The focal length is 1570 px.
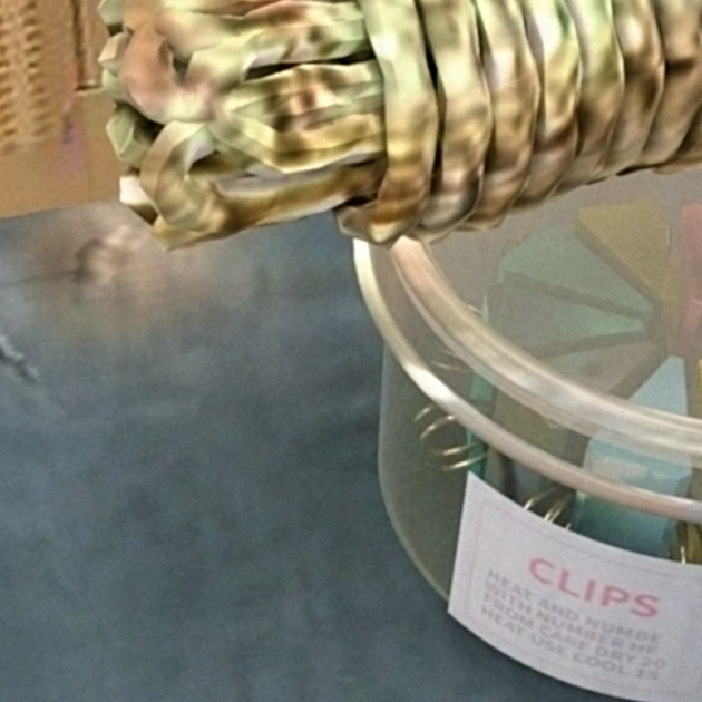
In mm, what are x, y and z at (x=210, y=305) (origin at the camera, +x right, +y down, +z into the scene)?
(-26, -8, 294)

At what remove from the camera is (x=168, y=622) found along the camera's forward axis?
0.794ft

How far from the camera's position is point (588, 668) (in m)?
0.229

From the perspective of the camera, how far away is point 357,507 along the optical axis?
0.260 meters

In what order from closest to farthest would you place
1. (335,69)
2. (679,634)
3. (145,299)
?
(335,69)
(679,634)
(145,299)

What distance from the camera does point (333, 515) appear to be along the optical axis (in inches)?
10.19

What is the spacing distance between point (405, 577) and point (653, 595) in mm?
49

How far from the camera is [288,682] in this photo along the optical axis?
23.5 cm

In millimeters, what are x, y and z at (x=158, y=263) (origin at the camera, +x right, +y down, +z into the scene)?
(-37, -17, 302)

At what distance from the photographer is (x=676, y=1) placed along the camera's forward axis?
20.1 cm

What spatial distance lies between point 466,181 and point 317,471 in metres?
0.085

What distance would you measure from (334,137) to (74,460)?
9.8 cm

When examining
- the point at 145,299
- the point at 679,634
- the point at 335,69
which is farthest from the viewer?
the point at 145,299

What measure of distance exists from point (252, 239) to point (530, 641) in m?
0.111

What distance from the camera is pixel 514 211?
211mm

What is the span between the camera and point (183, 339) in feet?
0.943

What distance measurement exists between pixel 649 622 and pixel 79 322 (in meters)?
0.124

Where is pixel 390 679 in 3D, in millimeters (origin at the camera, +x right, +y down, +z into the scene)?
(6, 50, 236)

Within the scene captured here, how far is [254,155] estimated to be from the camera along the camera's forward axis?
18.7 cm

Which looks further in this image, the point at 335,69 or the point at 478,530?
the point at 478,530

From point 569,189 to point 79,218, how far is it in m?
0.130
